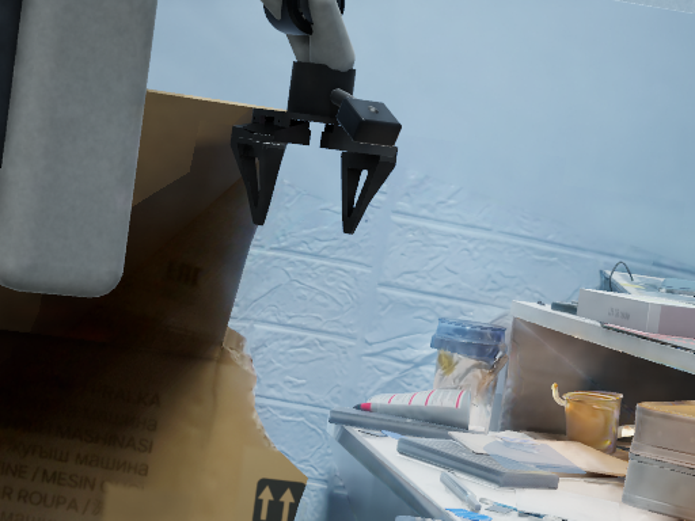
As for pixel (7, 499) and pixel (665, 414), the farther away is pixel (7, 499).
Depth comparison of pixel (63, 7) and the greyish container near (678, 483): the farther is the greyish container near (678, 483).
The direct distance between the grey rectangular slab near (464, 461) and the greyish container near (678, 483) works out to 0.19 m.
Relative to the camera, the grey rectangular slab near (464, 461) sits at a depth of 1.61 m.
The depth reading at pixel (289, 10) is 1.58 m.
